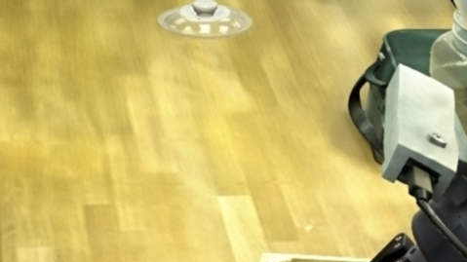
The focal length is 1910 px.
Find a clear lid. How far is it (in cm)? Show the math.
Position in the image: (222, 26)
Edge pixels: (157, 19), (252, 19)
Span in the image = 252 - 157 = 95 px
Actual span: about 9.6 cm
Depth = focal length * actual span / span in the image = 1910 * 9.6 / 95 = 193.0 cm
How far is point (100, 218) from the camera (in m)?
1.509
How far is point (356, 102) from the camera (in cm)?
172.7
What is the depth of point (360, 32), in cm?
193.7
